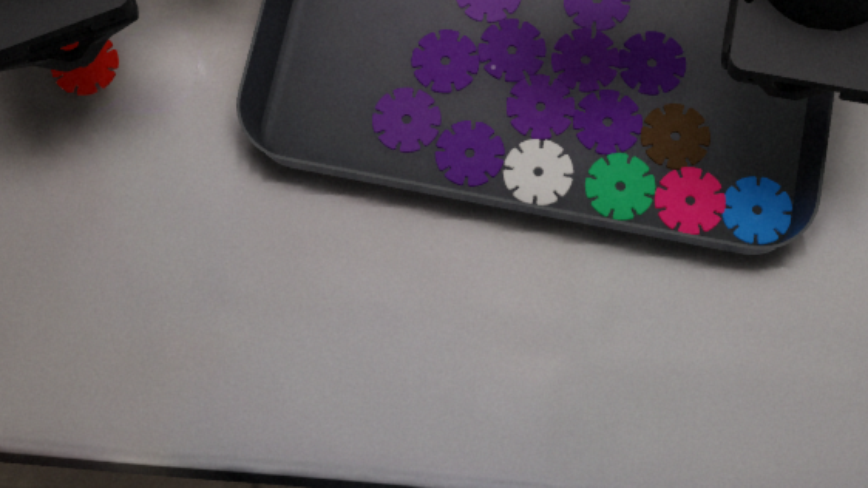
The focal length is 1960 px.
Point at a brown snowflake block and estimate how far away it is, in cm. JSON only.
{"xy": [661, 141], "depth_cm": 92.3}
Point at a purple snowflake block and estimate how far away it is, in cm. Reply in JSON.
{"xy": [652, 50], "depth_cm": 94.3}
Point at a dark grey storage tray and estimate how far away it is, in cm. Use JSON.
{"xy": [339, 44], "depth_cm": 95.0}
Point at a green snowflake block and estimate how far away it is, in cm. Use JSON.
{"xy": [604, 181], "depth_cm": 91.5}
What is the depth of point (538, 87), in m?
0.936
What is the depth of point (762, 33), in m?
0.780
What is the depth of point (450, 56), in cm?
94.3
